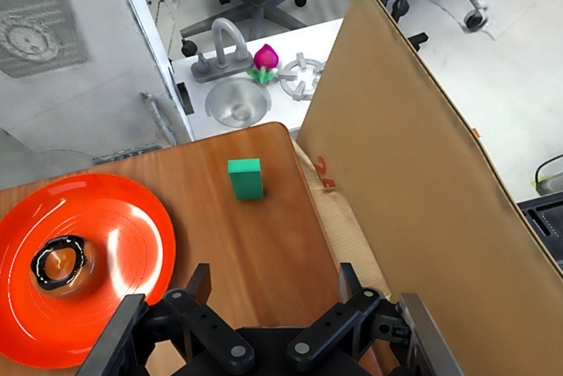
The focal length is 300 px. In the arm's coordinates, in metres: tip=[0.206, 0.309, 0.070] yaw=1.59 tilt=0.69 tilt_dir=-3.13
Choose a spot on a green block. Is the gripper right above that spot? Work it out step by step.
Green block: pixel (250, 170)
Where the gripper would land: (275, 284)
Error right in the image ≈ -0.022 m
Error up in the image ≈ 0.093 m
Image right, in the arm's axes = (cos(yaw), sin(yaw)) = (cos(1.59), sin(1.59)) = (-0.019, 1.000)
Image up, in the arm's axes = (-sin(yaw), cos(yaw)) = (-1.000, -0.019)
Move = error right × image right + error up × image up = -0.022 × (-0.019, 1.000) + 0.093 × (-1.000, -0.019) = (-0.093, -0.024) m
Target = tip + move = (0.206, 0.309) + (-0.093, -0.024) = (0.113, 0.285) m
Distance to move = √((-0.093)² + (-0.024)²) = 0.096 m
Lined up (within 0.02 m)? 0.096 ≥ 0.02, so no
